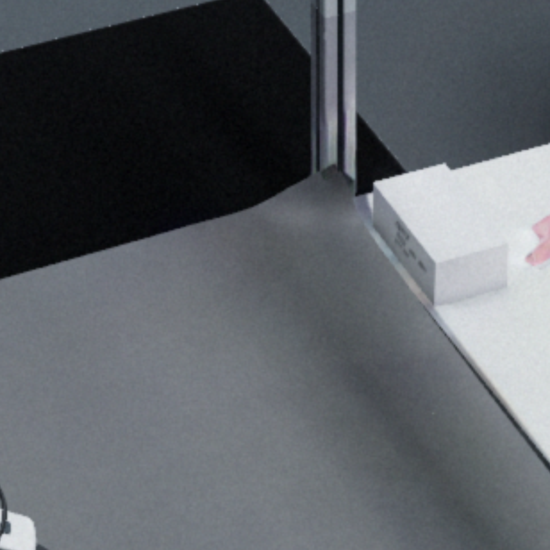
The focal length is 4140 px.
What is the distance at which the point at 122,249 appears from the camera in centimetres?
479.9

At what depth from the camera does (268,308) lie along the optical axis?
470.4 centimetres

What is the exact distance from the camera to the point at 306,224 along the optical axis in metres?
4.831

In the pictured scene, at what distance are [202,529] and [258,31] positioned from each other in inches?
43.30

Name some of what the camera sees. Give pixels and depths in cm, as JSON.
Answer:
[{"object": "white box", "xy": [431, 209], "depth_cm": 476.1}]

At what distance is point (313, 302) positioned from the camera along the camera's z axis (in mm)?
4711

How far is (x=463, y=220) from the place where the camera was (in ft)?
15.560

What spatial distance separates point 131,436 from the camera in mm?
4517

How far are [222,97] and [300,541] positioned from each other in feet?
3.195

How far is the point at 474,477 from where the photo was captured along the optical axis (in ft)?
14.606

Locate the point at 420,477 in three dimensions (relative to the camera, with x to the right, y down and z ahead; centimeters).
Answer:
(15.7, 21.8, 445.3)

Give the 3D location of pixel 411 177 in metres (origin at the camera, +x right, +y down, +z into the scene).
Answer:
(0.159, -0.113, 4.813)

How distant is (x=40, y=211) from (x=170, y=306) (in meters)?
0.353

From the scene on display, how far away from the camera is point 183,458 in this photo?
448.6 centimetres

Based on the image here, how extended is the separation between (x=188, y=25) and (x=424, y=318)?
0.804 m
